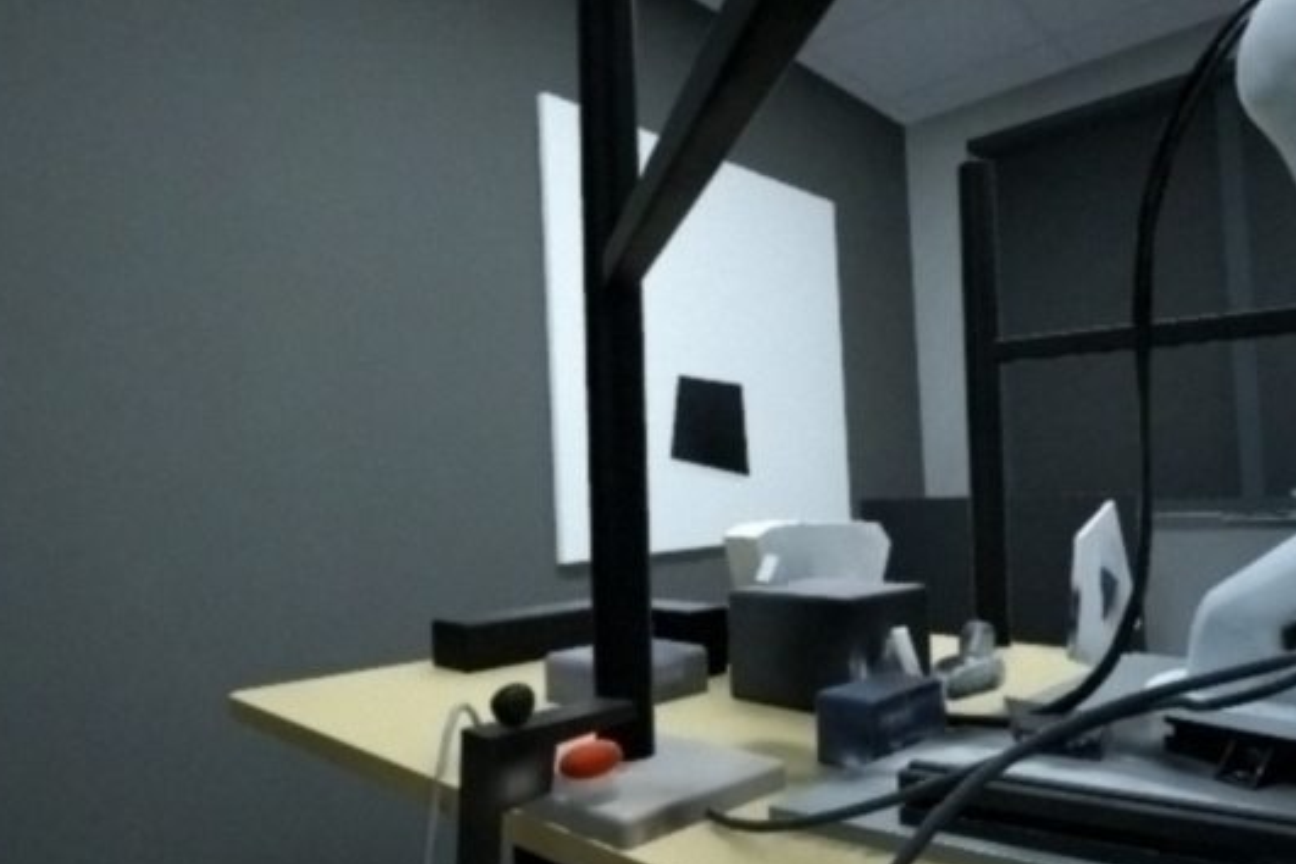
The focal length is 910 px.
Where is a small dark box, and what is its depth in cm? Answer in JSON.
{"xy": [914, 699], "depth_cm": 54.8}
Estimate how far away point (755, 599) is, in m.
0.700
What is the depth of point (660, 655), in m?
0.721
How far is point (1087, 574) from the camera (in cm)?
56.3
